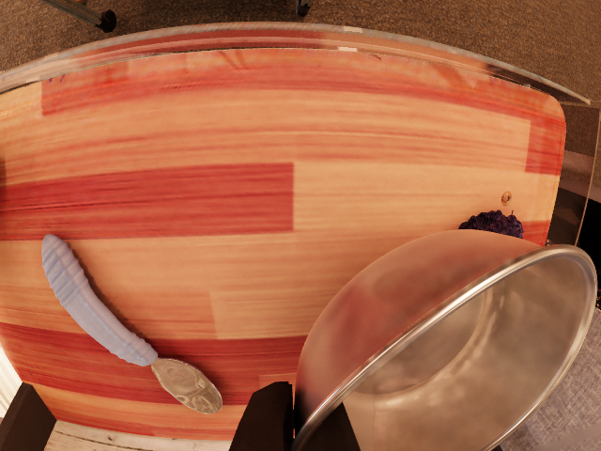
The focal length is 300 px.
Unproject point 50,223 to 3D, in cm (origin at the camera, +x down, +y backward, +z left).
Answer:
(-0.1, -11.1, 12.1)

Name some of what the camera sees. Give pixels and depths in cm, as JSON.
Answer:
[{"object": "spoon", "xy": [62, 263], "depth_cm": 10.6}, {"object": "silver metal pan", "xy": [437, 320], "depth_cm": 4.7}]

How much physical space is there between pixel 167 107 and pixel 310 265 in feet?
0.301

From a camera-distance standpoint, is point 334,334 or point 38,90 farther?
point 38,90

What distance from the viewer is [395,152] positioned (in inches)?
4.88

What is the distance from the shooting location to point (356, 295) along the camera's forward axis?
0.245 ft

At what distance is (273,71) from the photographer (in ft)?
0.348

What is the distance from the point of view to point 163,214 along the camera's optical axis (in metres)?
0.119

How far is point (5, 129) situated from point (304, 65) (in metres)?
0.147

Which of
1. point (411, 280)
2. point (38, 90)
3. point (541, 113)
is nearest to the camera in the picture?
point (411, 280)

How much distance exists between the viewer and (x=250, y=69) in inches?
4.11

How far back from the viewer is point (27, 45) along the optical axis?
0.431 metres

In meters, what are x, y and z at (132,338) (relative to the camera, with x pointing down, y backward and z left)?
(0.054, -0.122, 0.080)

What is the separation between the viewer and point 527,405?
0.090 m

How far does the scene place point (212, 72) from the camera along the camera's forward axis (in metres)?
0.103

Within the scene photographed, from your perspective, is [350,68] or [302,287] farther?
[302,287]

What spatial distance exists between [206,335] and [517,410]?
157 millimetres

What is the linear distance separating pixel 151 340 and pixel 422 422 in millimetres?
145
